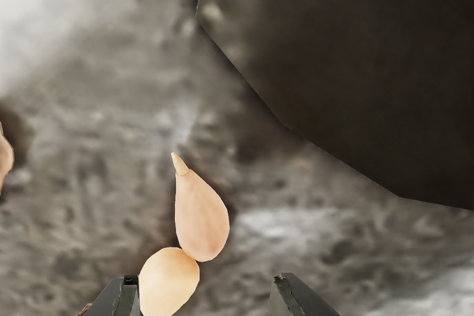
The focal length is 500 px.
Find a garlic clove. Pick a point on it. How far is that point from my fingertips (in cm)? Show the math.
Where the fingertips would meet: at (203, 300), depth ≈ 10.0 cm
Garlic clove: at (167, 266), depth ≈ 12.0 cm
Ahead = object depth - fingertip depth = 12.0 - 10.0 = 2.0 cm
Right of the fingertips ≈ -0.8 cm
Down from the fingertips ≈ -0.2 cm
Total distance = √(ahead² + right² + down²) = √(2.0² + (-0.8)² + (-0.2)²) = 2.2 cm
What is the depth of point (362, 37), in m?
0.098
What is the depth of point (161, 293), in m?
0.121
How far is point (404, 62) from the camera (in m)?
0.102
